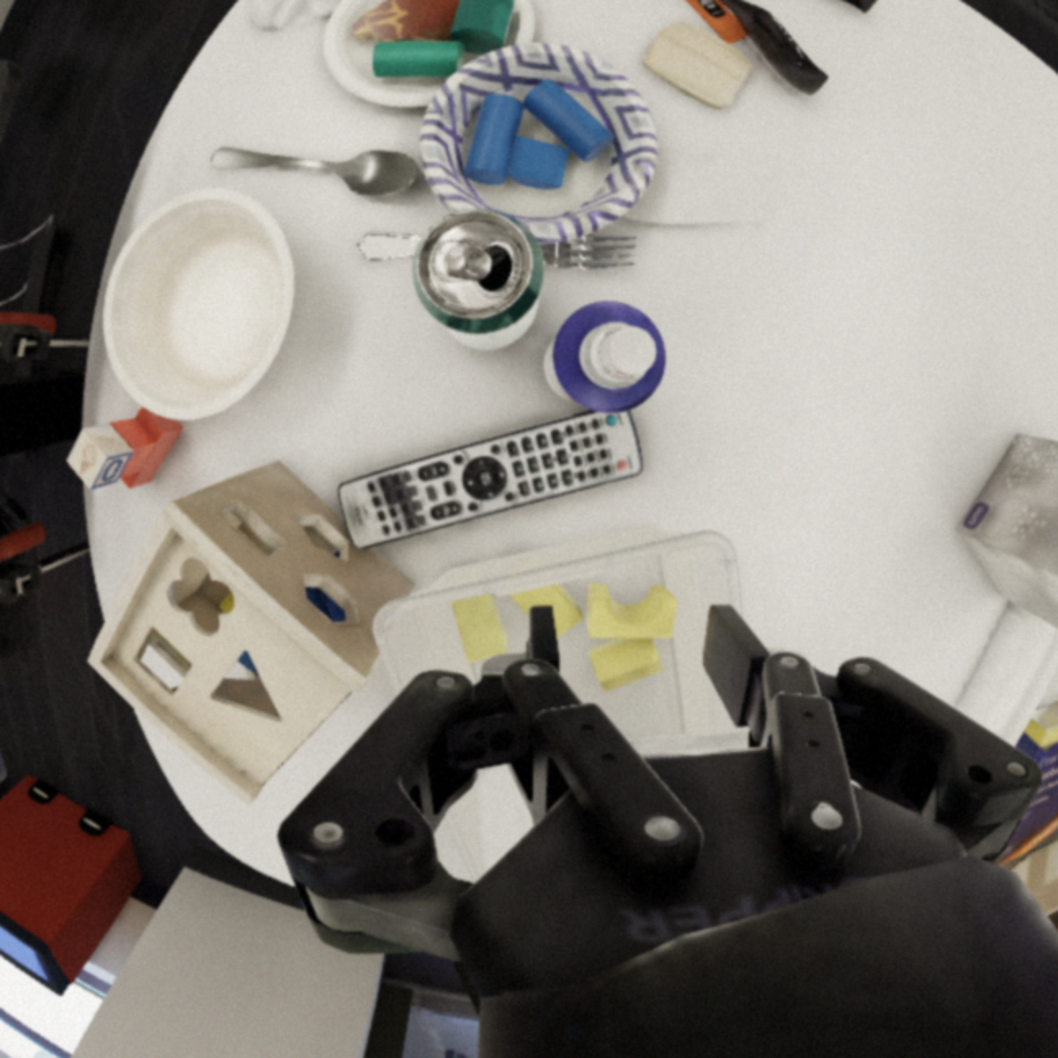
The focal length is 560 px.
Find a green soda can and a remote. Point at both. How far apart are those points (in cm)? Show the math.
Green soda can: pixel (476, 251), depth ≈ 23.9 cm
Remote: pixel (398, 506), depth ≈ 37.5 cm
Gap in the image plane ≈ 12.8 cm
Depth gap = 37.5 − 23.9 = 13.6 cm
Total distance = √(gap in the image plane² + depth gap²) = √(12.8² + 13.6²) = 18.7 cm
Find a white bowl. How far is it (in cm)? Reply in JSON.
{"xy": [233, 311], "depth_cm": 35.2}
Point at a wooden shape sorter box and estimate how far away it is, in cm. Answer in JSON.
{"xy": [259, 525], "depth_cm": 31.1}
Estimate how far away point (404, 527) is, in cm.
37.8
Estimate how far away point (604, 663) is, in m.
0.393
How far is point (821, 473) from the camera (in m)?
0.384
